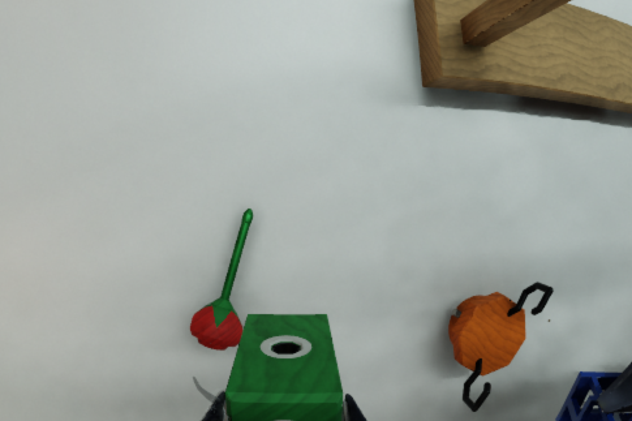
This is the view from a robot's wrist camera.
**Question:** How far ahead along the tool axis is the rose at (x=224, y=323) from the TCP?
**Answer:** Something like 9.9 centimetres.

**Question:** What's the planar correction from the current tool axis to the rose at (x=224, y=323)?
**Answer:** To center the rose at (x=224, y=323) on the tool axis, the gripper moves 3.6 centimetres to the left and 6.3 centimetres down.

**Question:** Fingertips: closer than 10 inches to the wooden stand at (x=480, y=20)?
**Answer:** yes

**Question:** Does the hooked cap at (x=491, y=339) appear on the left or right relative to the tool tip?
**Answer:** For the hooked cap at (x=491, y=339), it's right.

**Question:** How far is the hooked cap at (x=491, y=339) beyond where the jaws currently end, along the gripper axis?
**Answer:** The hooked cap at (x=491, y=339): 10.1 centimetres.

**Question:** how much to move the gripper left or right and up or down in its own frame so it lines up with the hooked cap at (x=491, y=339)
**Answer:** Move 12.9 centimetres to the right and 8.5 centimetres down.

